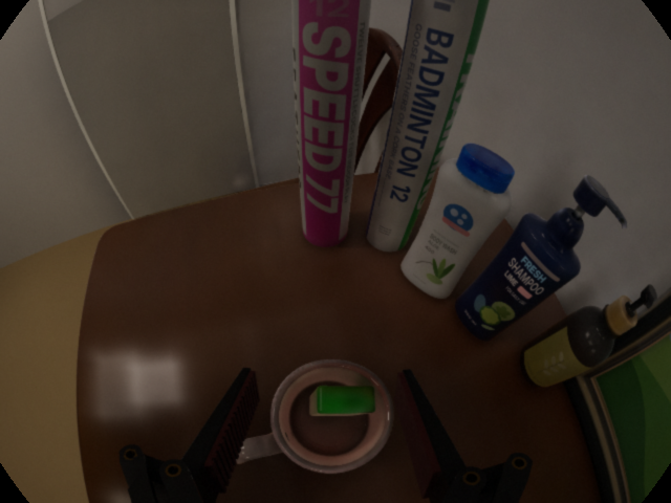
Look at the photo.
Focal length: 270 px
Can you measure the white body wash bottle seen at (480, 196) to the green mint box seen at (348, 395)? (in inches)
8.1 in or so.
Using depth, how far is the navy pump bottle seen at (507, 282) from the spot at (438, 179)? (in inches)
I get 5.1 in.
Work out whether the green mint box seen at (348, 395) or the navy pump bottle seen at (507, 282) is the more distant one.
The navy pump bottle, it's more distant.
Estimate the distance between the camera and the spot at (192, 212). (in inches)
The depth is 17.0 in.
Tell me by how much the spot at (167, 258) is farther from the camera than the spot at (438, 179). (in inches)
By about 4.7 in.
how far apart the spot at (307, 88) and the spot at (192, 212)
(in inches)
About 12.7 in, straight-line.
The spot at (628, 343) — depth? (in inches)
Approximately 7.1 in.
